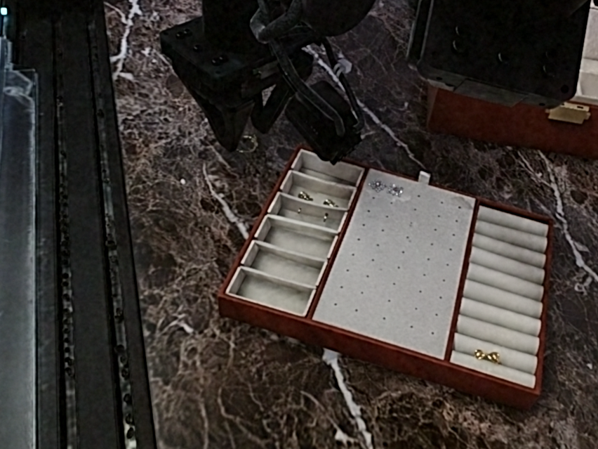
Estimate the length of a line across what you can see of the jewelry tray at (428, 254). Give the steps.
True size ≈ 21.5 cm
Opposite edges: (255, 222), (546, 314)
Size in pixels = √((546 − 255)² + (314 − 222)²) = 305 px
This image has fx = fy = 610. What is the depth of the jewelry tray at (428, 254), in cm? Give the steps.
Distance = focal length × true size ÷ size in pixels = 610 × 21.5 ÷ 305 = 43.0 cm
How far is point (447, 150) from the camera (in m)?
0.555
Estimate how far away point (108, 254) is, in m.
0.436
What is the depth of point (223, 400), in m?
0.369
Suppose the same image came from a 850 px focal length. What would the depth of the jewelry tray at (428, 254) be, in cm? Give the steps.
Distance = focal length × true size ÷ size in pixels = 850 × 21.5 ÷ 305 = 59.9 cm
